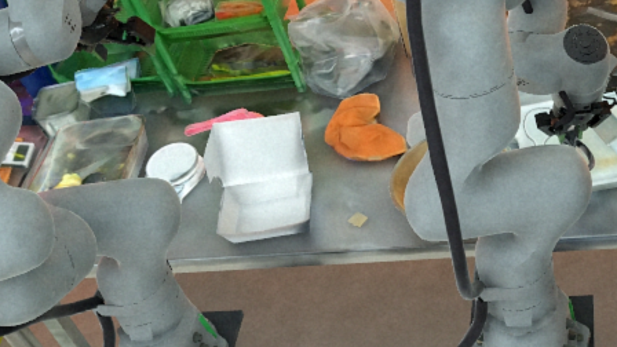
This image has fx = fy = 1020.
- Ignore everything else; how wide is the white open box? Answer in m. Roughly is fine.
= 0.2
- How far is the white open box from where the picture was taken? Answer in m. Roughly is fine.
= 2.0
